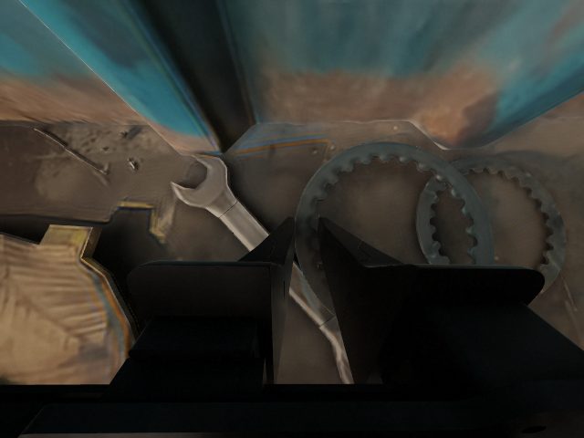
<question>Give the depth of the toothed metal ring near (478,256) relative to the camera.</question>
<answer>10.9 centimetres.</answer>
<question>Give the depth of the silver open-end wrench near (221,195) relative to the camera.</question>
<answer>14.1 centimetres.</answer>
<question>Give the depth of the point at (130,318) relative to the camera.</question>
<answer>11.3 centimetres.</answer>
<question>Give the depth of the point at (58,369) relative to the camera.</question>
<answer>10.3 centimetres.</answer>
<question>Give the depth of the point at (66,21) relative to the camera.</question>
<answer>6.6 centimetres.</answer>
<question>Give the depth of the point at (360,88) relative to the camera.</question>
<answer>12.9 centimetres.</answer>
<question>Range to the point at (367,103)?</question>
<answer>The point at (367,103) sits about 14.1 centimetres away.</answer>
